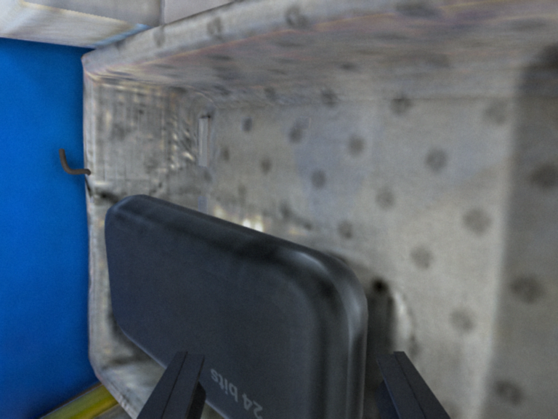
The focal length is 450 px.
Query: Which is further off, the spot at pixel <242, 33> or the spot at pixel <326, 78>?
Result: The spot at pixel <326, 78>.
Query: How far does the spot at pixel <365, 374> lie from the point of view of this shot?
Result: 25.0cm.
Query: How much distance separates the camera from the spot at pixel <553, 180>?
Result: 17.8cm.
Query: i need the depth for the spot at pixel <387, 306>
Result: 23.4cm.
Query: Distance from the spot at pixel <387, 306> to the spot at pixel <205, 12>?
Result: 16.9cm.
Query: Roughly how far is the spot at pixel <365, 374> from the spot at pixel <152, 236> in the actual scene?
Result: 14.5cm.
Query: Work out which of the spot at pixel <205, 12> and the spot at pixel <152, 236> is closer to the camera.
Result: The spot at pixel <205, 12>.
